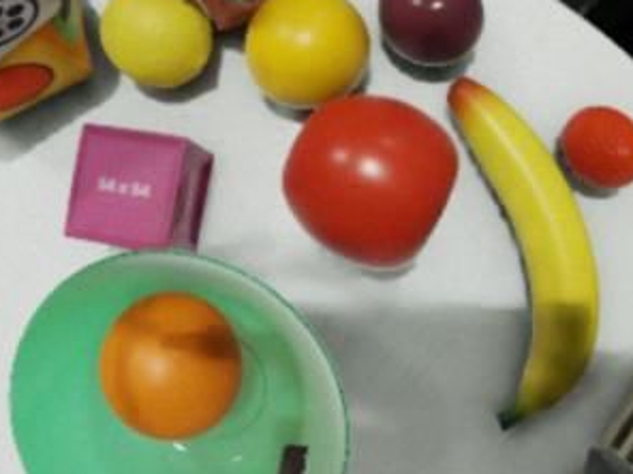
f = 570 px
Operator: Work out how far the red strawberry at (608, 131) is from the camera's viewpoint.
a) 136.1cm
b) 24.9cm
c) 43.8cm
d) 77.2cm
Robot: b)
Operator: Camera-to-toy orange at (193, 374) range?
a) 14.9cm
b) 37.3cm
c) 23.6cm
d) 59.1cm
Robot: c)
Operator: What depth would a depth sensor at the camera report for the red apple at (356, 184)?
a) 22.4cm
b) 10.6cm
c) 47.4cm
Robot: a)
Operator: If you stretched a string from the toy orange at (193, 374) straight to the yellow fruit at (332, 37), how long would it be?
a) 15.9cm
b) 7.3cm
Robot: a)
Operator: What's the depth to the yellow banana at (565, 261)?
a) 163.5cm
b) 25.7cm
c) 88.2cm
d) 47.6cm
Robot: b)
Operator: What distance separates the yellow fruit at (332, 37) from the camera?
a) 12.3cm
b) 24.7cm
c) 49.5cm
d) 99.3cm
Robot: b)
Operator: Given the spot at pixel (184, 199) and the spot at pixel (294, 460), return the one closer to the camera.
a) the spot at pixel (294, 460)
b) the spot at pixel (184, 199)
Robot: a)
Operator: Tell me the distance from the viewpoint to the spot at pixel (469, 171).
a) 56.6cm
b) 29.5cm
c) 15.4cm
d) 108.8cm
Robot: b)
